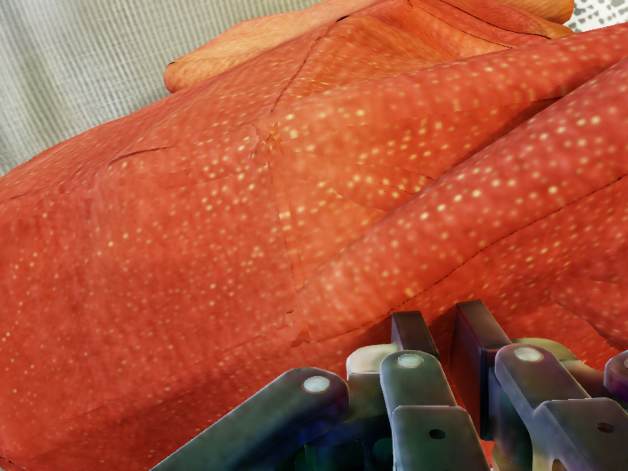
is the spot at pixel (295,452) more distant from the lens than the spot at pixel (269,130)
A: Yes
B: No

B

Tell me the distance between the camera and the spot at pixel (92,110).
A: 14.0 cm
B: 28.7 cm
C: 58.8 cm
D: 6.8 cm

C

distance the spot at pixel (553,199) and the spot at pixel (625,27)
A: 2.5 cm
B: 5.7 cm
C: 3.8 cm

B

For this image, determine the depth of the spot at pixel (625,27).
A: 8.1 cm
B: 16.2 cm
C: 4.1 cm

B

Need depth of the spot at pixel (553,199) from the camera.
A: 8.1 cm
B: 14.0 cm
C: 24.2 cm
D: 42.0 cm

B

